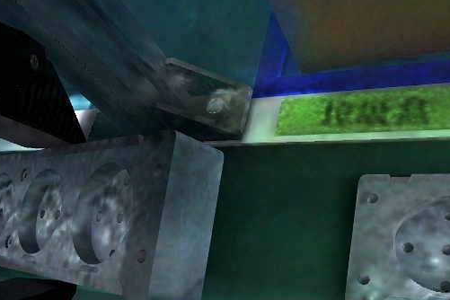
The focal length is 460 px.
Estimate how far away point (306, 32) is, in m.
0.224
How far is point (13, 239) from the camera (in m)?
0.203
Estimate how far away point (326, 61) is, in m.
0.241
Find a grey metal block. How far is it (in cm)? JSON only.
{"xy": [77, 213], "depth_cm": 17.5}
